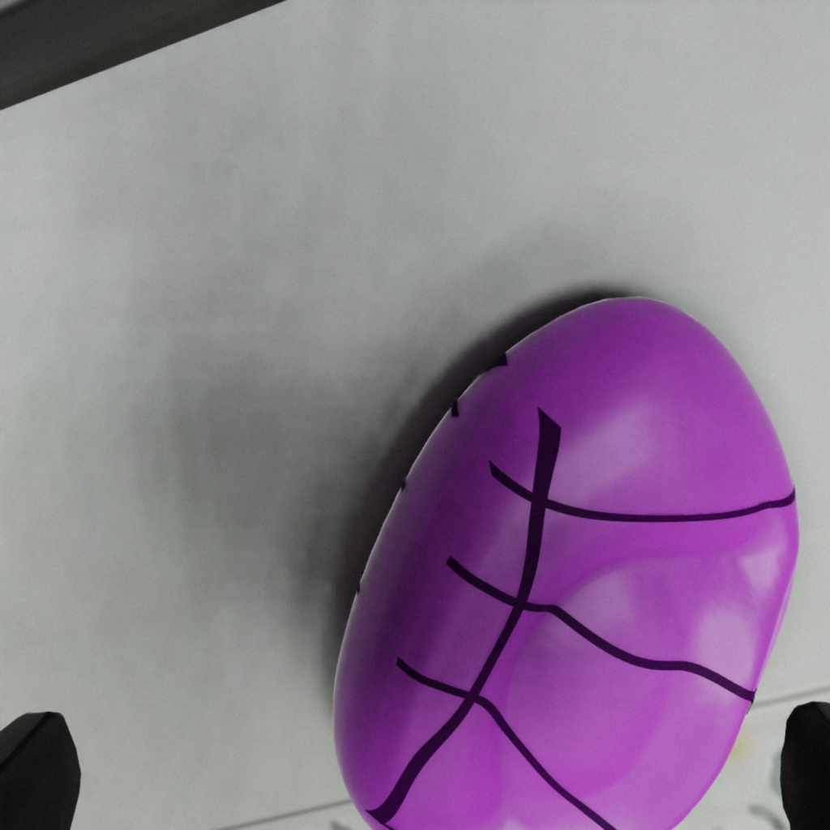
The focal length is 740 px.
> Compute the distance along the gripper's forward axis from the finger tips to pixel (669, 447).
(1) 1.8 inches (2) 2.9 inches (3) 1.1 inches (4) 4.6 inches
2
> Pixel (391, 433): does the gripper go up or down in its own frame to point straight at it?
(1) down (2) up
1
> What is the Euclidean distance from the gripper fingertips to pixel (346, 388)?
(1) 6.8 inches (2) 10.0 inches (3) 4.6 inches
3
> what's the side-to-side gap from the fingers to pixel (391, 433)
Left by 0.3 inches
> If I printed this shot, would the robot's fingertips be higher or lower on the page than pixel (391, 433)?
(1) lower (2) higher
1
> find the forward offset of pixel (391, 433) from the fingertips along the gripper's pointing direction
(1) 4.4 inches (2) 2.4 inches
1
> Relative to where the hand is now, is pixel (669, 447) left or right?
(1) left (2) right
2
